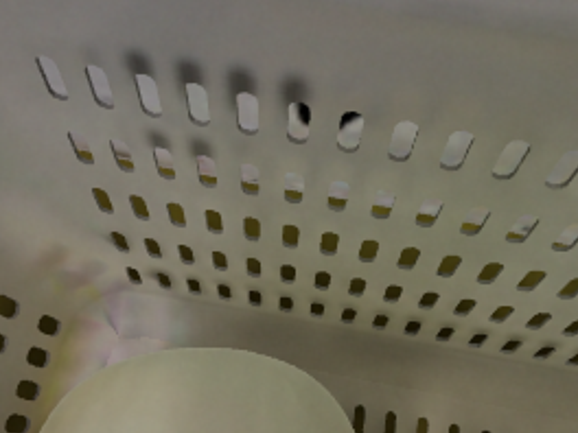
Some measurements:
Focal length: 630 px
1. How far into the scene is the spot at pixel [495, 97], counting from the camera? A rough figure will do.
0.08 m
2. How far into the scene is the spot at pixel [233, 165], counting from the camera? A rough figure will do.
0.10 m
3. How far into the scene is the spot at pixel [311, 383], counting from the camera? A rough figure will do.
0.11 m
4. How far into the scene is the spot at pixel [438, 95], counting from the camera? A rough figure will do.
0.08 m
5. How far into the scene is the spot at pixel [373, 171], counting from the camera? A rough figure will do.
0.10 m
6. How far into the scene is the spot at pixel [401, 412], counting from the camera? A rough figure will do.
0.15 m
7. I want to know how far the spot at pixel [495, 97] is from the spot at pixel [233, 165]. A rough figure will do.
0.04 m
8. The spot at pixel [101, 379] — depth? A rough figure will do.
0.10 m
